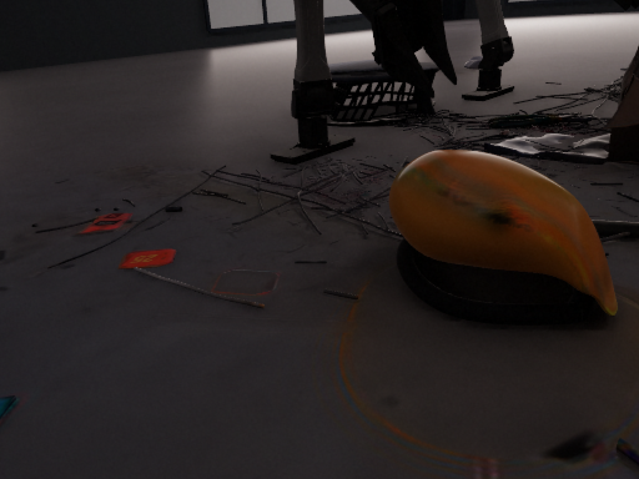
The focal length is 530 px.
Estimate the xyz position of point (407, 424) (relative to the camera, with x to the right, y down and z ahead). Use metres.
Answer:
(0.064, 0.136, 0.392)

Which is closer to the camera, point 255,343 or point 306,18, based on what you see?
point 255,343

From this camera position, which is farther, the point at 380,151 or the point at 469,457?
the point at 380,151

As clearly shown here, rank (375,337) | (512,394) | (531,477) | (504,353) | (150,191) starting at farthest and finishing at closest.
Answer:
(150,191)
(375,337)
(504,353)
(512,394)
(531,477)

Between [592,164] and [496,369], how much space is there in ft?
2.09

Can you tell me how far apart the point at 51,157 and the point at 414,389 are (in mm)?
1169

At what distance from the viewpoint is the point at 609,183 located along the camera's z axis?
84.0cm

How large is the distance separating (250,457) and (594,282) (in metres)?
0.32

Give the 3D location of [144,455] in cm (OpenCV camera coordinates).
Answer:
(-12.6, 15.6, 37.0)

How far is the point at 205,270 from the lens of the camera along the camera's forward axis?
25.32 inches

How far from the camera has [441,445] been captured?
372 mm

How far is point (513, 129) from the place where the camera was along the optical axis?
1221 mm

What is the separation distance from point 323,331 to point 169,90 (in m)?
2.13

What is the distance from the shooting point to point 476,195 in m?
0.48

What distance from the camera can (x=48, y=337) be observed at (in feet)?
1.70

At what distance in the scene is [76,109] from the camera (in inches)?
79.99

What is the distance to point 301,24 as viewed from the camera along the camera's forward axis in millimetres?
990
